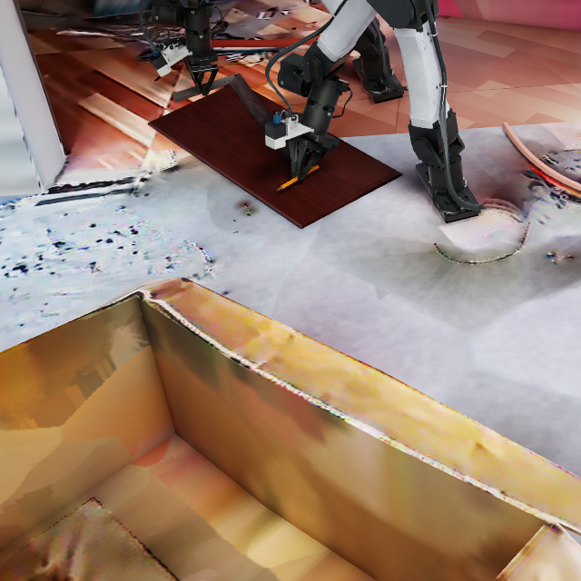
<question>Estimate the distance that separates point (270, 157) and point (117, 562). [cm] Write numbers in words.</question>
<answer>One hundred seven centimetres.</answer>
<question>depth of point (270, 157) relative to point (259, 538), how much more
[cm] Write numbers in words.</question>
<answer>Eighty-three centimetres.</answer>
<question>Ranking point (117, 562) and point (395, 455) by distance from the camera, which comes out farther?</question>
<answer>Point (117, 562).</answer>
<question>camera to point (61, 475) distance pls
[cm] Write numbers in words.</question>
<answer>One hundred sixty-four centimetres.</answer>
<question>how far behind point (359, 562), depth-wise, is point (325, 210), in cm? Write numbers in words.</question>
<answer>Seventy-two centimetres.</answer>
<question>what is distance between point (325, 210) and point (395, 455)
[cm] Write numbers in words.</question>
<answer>Ninety-six centimetres.</answer>
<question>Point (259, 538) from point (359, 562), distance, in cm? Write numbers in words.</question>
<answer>Fifteen centimetres.</answer>
